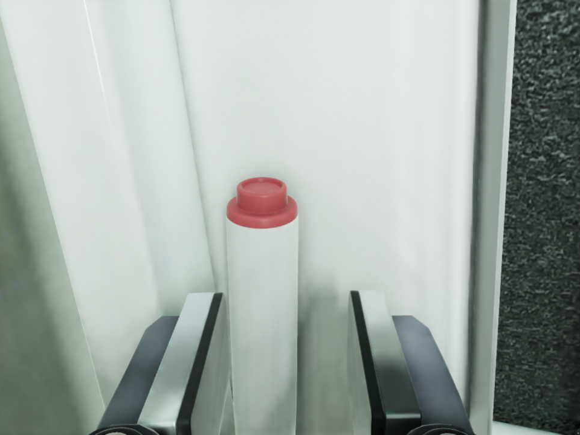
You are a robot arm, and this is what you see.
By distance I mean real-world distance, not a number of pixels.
Going straight from the point at (350, 411) to the point at (564, 408) covers 85 cm.
Of the point at (350, 411) and the point at (431, 199), the shallower in depth is the point at (431, 199).
The direct distance between the point at (153, 409) and the point at (307, 211) works out to 7 cm.
The point at (545, 217) is at a depth of 77 cm.
The picture puts the point at (153, 409) at a depth of 8 cm.
The distance from the camera to the point at (564, 408) is 87 cm.
The camera depth at the point at (199, 409) is 8 cm.
